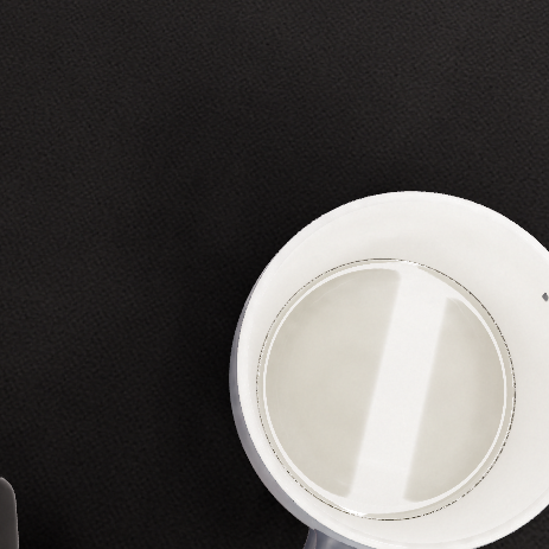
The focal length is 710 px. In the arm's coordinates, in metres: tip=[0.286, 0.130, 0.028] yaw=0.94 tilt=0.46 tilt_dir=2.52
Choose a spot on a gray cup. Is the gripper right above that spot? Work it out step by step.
Gray cup: pixel (471, 371)
Where the gripper would land: (314, 513)
Offset right in the picture ≈ 0.049 m
Offset up in the picture ≈ 0.037 m
Picture right, in the arm's axes = (cos(yaw), sin(yaw)) = (cos(0.94), sin(0.94)) = (0.590, 0.808)
Picture up, in the arm's axes = (-sin(yaw), cos(yaw)) = (-0.808, 0.590)
Move = offset right * picture right + offset up * picture up = 0.049 * (0.590, 0.808) + 0.037 * (-0.808, 0.590) = (-0.001, 0.061) m
Goal = tip + move = (0.286, 0.130) + (-0.001, 0.061) = (0.285, 0.191) m
Distance to move = sqrt((-0.001)^2 + 0.061^2) = 0.061 m
Lined up (within 0.02 m)? 0.061 >= 0.02, so no
